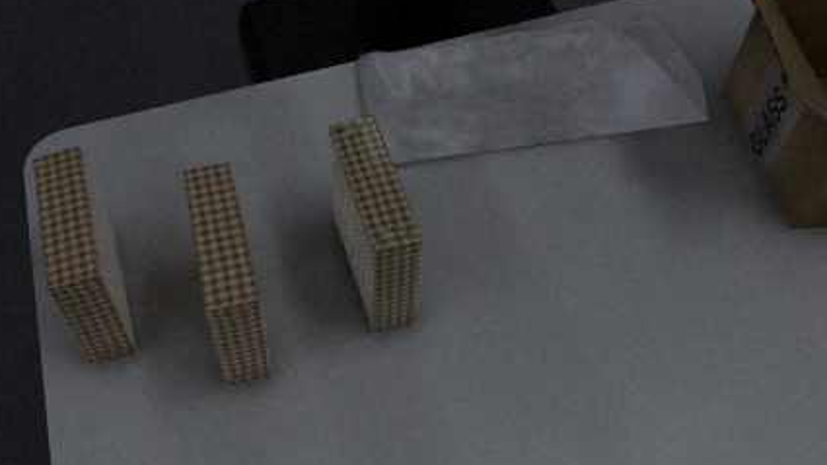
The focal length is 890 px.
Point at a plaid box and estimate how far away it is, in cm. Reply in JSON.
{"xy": [372, 224], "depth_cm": 52.2}
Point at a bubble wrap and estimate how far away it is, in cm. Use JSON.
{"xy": [635, 65], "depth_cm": 72.2}
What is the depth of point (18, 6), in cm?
202.6
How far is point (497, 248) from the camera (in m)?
0.631
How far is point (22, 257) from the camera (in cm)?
159.3
